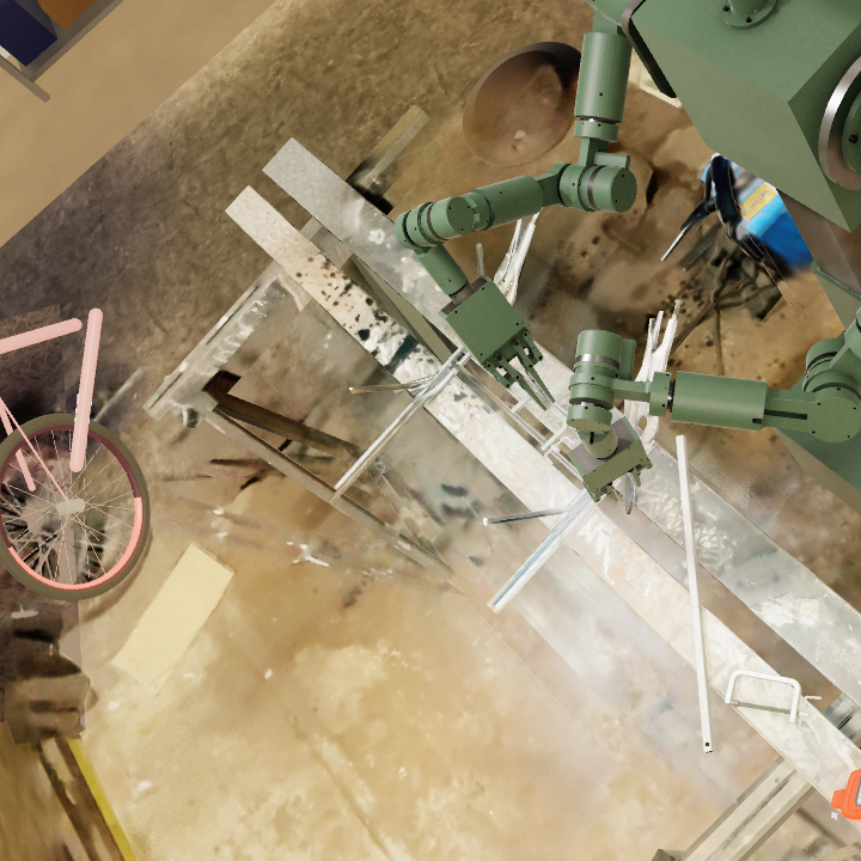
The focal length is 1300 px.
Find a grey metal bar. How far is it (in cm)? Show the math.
Location: (689, 521)
Opposite edges: (680, 435), (709, 753)
Size in the image = √((709 - 680)² + (753 - 435)²) = 319 px
Physical size ≈ 50.3 cm
Distance = focal length · physical size / size in the image = 1300 · 50.3 / 319 = 205.0 cm
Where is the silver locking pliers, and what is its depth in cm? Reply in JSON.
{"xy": [510, 267], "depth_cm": 232.4}
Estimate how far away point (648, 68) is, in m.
1.815
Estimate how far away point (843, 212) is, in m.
1.716
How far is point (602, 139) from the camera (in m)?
2.010
